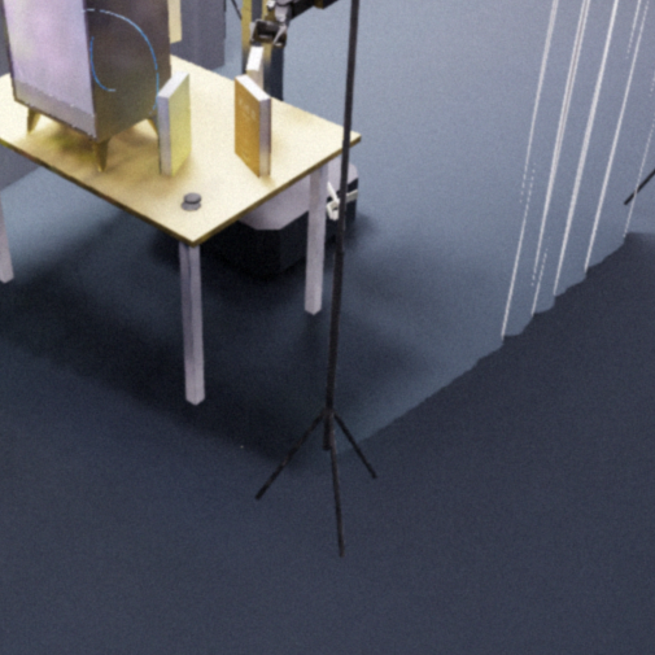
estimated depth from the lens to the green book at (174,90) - 3.17 m
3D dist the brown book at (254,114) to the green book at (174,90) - 0.25 m
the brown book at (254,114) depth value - 3.19 m
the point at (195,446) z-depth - 3.47 m
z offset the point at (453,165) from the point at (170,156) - 1.58 m
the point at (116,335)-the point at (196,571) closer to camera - The point at (196,571)
